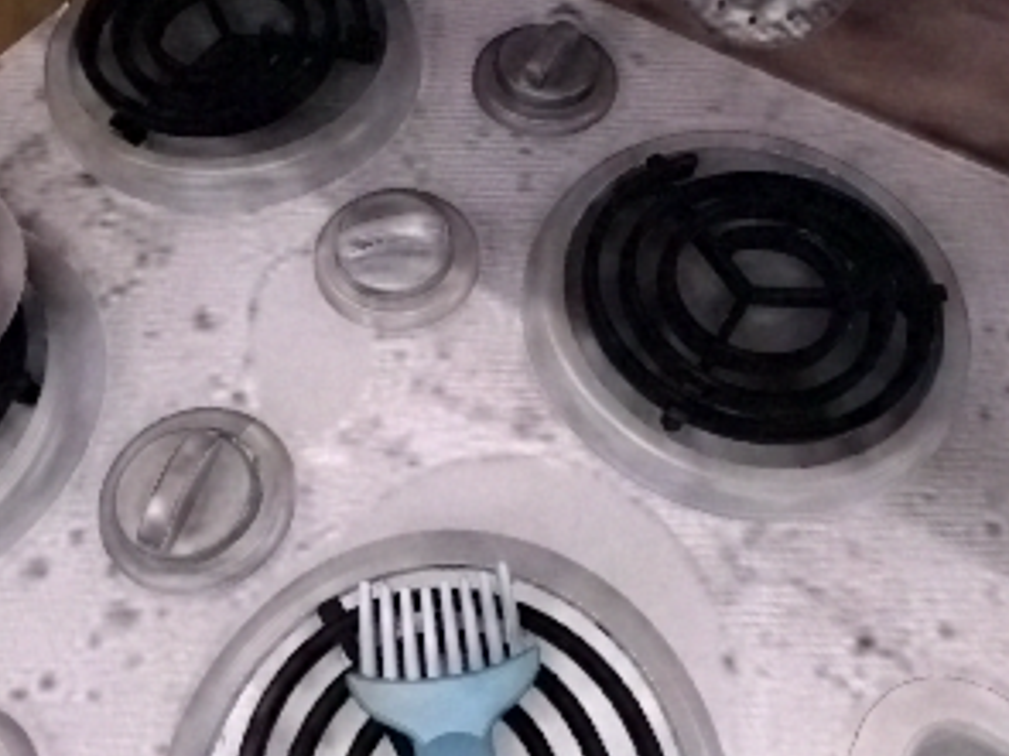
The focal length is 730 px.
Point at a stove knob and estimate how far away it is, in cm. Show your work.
Pixel: (555, 83)
Opposite edges: (495, 64), (601, 64)
Apparent size = 601 − 495 = 106 px
Physical size ≈ 3.8 cm
Distance = focal length × physical size ÷ apparent size = 730 × 3.8 ÷ 106 = 26.2 cm
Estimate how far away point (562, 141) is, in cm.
26.0
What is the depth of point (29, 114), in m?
0.26
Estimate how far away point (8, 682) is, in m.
0.18
